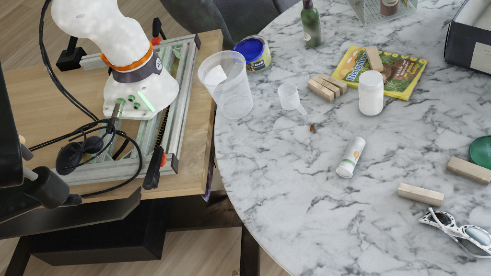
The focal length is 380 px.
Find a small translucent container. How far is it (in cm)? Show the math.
Pixel: (287, 94)
Edges: (281, 104), (299, 97)
Span in pixels = sqrt((299 - 281)**2 + (104 - 97)**2) = 19 px
True span ~ 4.7 cm
Depth = focal length * true span / span in pixels = 380 * 4.7 / 19 = 94.0 cm
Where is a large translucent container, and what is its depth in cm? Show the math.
Pixel: (213, 73)
Edges: (218, 52), (230, 118)
Span in pixels = sqrt((230 - 218)**2 + (118 - 52)**2) = 67 px
True span ~ 16.4 cm
Depth = focal length * true span / span in pixels = 380 * 16.4 / 67 = 93.0 cm
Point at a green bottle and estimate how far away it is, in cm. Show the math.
Pixel: (310, 20)
Edges: (302, 25), (320, 22)
Span in pixels = sqrt((320 - 302)**2 + (25 - 22)**2) = 18 px
True span ~ 4.7 cm
Depth = focal length * true span / span in pixels = 380 * 4.7 / 18 = 99.2 cm
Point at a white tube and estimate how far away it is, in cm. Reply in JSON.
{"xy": [355, 151], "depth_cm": 78.7}
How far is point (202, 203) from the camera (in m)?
1.614
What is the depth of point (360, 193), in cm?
76.1
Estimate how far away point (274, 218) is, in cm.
77.6
